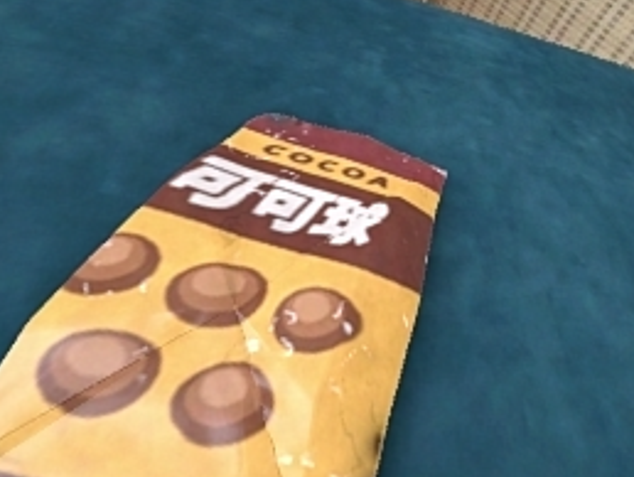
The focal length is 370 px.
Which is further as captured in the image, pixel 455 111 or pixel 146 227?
pixel 455 111

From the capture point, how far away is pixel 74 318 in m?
0.11

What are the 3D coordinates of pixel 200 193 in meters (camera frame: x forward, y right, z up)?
(0.131, -0.034, 0.017)

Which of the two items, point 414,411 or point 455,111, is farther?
point 455,111

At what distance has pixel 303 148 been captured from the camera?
15.8cm

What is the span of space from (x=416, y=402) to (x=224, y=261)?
7.7cm

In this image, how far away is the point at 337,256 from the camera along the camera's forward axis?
122 millimetres

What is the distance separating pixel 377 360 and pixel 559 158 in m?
0.18

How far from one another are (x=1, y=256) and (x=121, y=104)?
75mm

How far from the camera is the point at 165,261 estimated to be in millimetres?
117

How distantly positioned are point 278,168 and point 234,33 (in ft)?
0.39

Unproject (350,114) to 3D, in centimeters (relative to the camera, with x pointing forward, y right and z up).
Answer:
(19.5, 2.2, 6.9)

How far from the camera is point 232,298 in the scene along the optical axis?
11.5cm

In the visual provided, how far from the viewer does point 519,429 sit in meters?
0.12

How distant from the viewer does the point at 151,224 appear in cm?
12.2

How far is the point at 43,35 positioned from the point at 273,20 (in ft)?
0.36

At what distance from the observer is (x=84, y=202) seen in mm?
151

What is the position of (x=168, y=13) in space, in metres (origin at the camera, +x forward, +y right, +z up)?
(0.216, -0.076, 0.127)

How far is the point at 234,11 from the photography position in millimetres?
228

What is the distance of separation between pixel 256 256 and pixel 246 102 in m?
0.10
